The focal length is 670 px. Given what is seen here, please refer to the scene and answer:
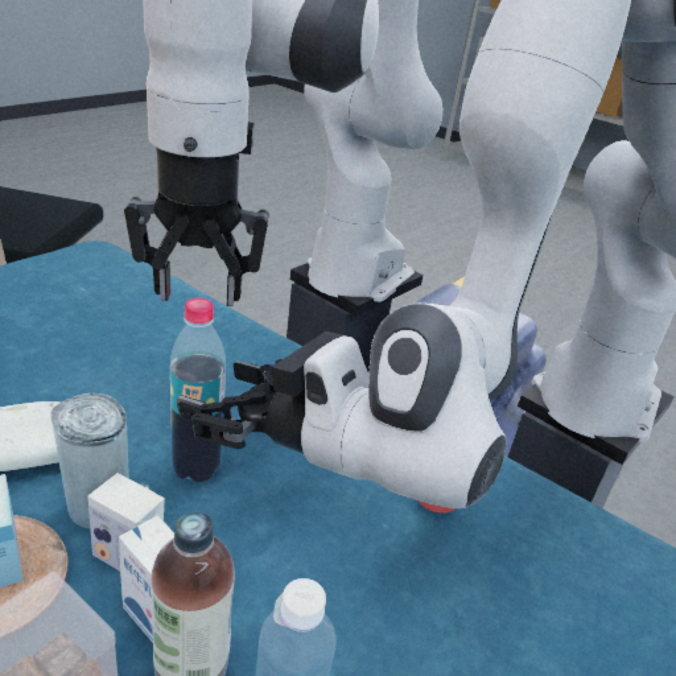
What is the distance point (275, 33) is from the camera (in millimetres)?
582

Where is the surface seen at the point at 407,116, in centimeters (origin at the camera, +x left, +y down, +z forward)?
(-10.5, -33.4, 101.2)

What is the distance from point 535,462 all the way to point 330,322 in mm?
439

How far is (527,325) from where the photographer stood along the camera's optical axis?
119.8 centimetres

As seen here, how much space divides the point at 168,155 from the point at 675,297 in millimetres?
669

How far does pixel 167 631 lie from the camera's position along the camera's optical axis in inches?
21.27

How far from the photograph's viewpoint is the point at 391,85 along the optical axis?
101.0cm

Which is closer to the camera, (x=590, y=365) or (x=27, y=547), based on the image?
(x=27, y=547)

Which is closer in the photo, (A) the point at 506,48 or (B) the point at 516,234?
(A) the point at 506,48

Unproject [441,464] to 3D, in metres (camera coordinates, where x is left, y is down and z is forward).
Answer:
(-0.088, 0.107, 0.566)

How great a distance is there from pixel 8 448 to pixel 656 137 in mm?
810

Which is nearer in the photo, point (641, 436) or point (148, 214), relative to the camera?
point (148, 214)

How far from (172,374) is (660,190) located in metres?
0.592

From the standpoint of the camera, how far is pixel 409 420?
0.571 metres

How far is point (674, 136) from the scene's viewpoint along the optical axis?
28.52 inches

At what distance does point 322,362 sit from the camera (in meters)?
0.611

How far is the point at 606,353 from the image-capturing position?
36.01 inches

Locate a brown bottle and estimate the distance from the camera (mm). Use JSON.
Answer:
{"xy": [201, 622], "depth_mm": 530}
